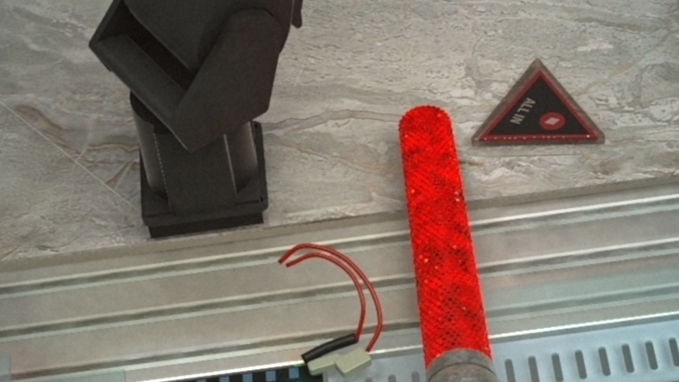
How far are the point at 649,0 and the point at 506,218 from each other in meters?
0.18

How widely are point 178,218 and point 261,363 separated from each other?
0.318ft

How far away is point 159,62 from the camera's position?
3.932 feet

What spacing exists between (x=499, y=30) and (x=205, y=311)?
24.3cm

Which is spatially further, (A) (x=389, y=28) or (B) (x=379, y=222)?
(A) (x=389, y=28)

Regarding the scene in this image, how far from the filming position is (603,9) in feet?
4.31

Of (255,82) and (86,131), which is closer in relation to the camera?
(255,82)

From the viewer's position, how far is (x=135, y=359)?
1.18 meters

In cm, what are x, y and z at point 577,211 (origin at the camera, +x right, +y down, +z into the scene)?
(12.0, 1.0, 121.0)

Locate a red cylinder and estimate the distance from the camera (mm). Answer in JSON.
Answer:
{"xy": [459, 353], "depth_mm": 1092}

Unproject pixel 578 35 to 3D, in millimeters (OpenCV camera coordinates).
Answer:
(129, -84, 1300)

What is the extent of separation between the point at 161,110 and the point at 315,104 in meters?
0.15

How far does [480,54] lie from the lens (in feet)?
4.26

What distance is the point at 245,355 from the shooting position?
116.3cm

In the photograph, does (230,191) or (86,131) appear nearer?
(230,191)

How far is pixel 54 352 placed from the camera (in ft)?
3.87

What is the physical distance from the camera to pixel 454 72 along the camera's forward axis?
129.0 cm

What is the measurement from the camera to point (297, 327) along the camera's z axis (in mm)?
1172
